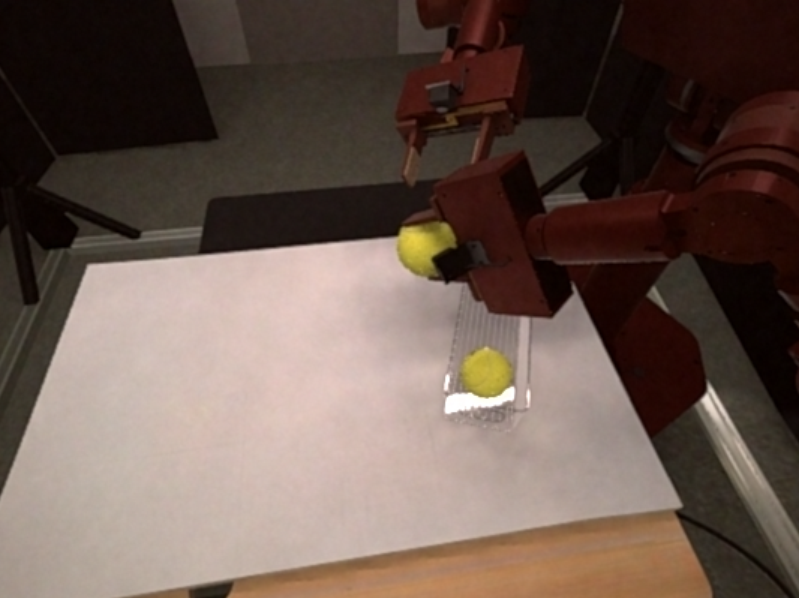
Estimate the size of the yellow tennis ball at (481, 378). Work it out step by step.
Real span ~ 6.7 cm
Edge pixels: (467, 392), (505, 355)
Span in pixels = sqrt((505 - 467)**2 + (392 - 355)**2) = 53 px
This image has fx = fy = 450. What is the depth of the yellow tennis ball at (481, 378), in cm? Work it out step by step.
Distance from the camera = focal length * real span / span in pixels = 450 * 6.7 / 53 = 56.9 cm
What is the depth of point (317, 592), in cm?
49.5
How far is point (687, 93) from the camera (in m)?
0.704
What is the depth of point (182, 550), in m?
0.503
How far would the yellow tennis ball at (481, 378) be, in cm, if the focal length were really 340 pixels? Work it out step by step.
Distance from the camera = focal length * real span / span in pixels = 340 * 6.7 / 53 = 43.0 cm
